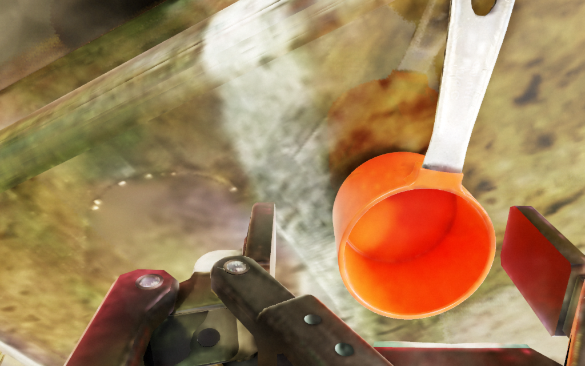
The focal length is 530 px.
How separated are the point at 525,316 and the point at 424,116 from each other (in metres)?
0.141

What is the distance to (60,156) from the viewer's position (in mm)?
199

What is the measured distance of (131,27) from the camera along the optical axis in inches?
13.72

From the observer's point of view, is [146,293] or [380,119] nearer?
[146,293]

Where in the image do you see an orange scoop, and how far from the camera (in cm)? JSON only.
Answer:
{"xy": [401, 230], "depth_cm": 20.8}

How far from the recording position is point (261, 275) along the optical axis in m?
0.116

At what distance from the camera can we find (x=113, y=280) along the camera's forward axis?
24.8 cm

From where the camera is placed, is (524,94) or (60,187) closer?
(524,94)

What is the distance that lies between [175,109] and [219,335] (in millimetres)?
93

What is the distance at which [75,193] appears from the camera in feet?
0.694

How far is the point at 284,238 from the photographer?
0.229m

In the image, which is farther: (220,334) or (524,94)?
(524,94)

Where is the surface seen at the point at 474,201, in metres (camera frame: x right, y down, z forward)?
(0.058, 0.006, 0.167)

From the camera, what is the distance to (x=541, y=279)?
5.59 inches

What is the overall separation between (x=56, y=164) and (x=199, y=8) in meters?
0.176

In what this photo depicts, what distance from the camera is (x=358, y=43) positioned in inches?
6.61

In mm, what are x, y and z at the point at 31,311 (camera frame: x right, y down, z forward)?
(-132, 65, 265)

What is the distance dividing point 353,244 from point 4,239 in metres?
0.151
